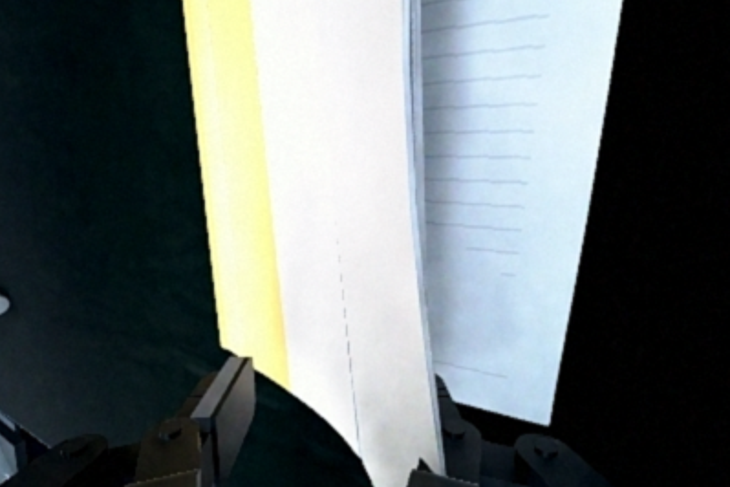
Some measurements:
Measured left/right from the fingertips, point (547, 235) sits 2.9 inches right.
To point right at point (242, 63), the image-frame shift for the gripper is up.
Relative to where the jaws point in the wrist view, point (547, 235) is 2.0 inches up.
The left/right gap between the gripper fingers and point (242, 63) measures 1.1 inches left.
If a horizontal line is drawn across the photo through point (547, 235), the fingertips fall below it.
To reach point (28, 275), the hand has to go left.
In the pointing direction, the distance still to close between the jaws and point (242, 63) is 1.1 inches.
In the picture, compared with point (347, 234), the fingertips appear lower.
